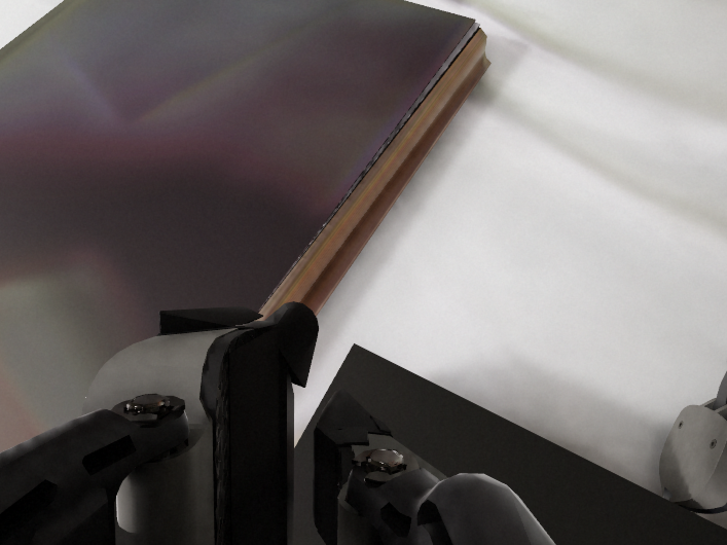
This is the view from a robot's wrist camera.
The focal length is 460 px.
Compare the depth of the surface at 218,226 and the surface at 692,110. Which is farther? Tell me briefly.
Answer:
the surface at 692,110
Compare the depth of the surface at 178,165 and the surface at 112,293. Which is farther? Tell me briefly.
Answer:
the surface at 178,165
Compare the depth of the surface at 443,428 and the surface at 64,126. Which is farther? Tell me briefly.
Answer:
the surface at 64,126
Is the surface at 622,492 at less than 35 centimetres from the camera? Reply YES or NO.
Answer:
YES
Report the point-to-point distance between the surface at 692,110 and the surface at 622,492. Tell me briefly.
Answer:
Somewhere around 31.8 centimetres.
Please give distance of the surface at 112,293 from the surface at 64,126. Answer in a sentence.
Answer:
That's roughly 17.4 centimetres.
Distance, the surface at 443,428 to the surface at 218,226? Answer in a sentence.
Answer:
It comes to 19.5 centimetres.
